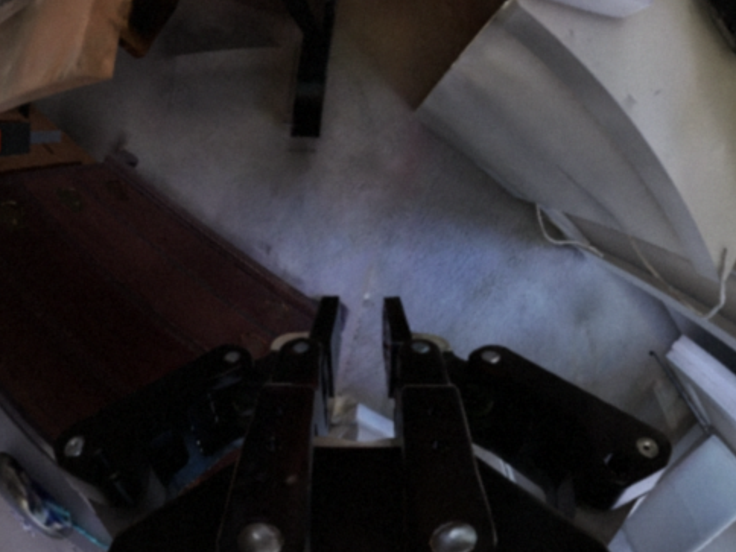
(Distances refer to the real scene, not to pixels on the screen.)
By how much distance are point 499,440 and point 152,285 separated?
63.3 cm

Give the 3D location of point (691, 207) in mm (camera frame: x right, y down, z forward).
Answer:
(289, -61, 197)

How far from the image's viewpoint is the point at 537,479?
0.07 metres

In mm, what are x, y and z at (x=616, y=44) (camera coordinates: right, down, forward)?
(187, -173, 160)

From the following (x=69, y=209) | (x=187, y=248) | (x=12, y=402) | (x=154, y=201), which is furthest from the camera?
(x=154, y=201)

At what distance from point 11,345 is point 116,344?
0.545ft

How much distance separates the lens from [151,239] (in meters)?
0.64

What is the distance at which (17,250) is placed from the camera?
0.34 meters

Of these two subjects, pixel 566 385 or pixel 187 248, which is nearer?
pixel 566 385

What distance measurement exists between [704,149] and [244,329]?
0.74 metres

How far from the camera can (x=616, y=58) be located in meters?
0.16

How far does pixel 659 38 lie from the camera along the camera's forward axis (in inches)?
5.96

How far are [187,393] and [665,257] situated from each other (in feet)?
2.23

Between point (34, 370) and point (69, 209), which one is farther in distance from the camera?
point (69, 209)

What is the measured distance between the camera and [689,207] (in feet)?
0.65

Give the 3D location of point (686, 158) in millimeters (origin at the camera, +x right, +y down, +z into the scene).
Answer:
(274, -100, 184)

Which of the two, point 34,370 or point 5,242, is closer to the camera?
point 34,370

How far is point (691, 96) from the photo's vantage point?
0.16 m

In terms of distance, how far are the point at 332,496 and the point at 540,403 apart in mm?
49

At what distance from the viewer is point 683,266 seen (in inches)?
15.23

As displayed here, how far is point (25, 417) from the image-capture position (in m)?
0.20

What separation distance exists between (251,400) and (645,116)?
307 mm

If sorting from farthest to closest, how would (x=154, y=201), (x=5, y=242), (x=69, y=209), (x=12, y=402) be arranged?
(x=154, y=201), (x=69, y=209), (x=5, y=242), (x=12, y=402)
